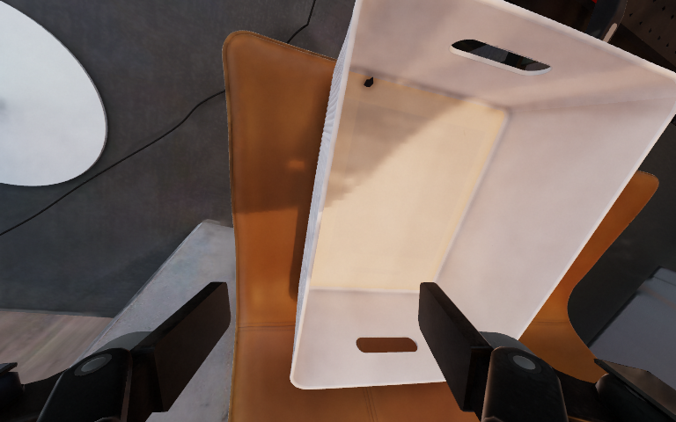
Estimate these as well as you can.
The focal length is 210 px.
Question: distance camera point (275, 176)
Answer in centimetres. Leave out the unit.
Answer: 29.8

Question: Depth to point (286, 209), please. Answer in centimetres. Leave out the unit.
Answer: 32.6

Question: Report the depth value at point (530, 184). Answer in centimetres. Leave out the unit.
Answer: 28.3

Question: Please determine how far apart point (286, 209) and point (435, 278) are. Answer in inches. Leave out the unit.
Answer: 12.7

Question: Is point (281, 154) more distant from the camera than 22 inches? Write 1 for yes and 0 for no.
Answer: 0

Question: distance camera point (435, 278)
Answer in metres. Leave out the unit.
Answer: 0.427

